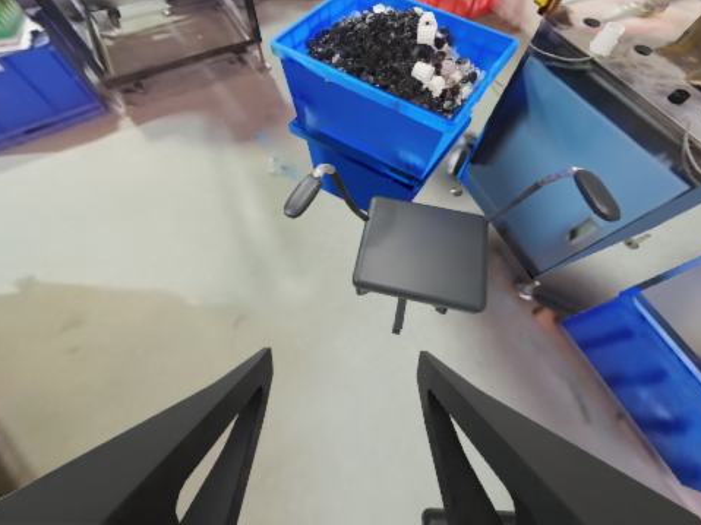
the white plastic cup at pixel (x=610, y=38) distance from the blue parts bin at pixel (x=362, y=116): 544 millimeters
depth of the white plastic cup at pixel (x=610, y=38): 586 millimeters
depth order point (x=603, y=379) vs the dark grey office chair at pixel (x=438, y=255) - farther: point (x=603, y=379)
the blue parts bin at pixel (x=362, y=116) camera depth: 747 millimeters
shallower of point (x=441, y=389) and point (x=637, y=138): point (x=441, y=389)
